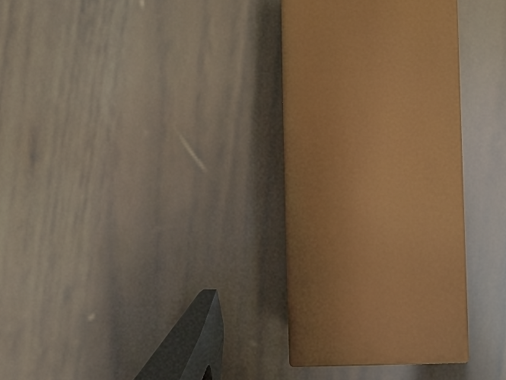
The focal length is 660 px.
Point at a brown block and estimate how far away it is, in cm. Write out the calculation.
Position in the image: (401, 48)
Endpoints: (283, 141), (461, 136)
Size in the image = √((461 − 283)² + (141 − 136)²) = 178 px
True size ≈ 3.8 cm
Distance = focal length × true size / size in the image = 660 × 3.8 / 178 = 14.1 cm
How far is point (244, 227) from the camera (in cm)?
19.5
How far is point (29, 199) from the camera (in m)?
0.195
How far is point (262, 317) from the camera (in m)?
0.194
